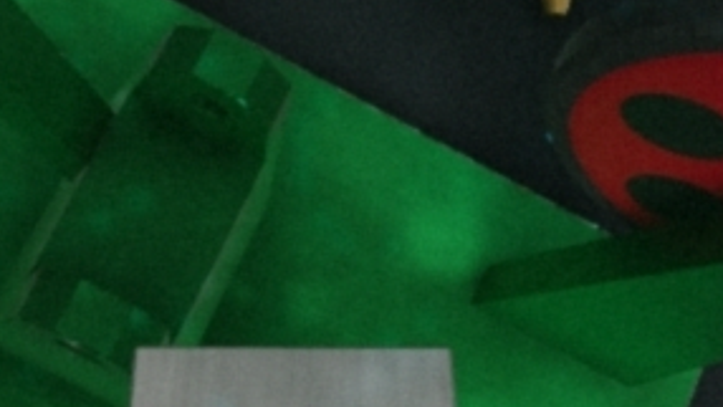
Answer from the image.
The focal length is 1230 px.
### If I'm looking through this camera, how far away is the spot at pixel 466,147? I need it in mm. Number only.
339

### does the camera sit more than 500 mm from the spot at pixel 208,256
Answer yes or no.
No.

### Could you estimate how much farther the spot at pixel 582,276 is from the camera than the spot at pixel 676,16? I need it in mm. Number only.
78

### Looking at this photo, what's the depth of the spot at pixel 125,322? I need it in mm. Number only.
203

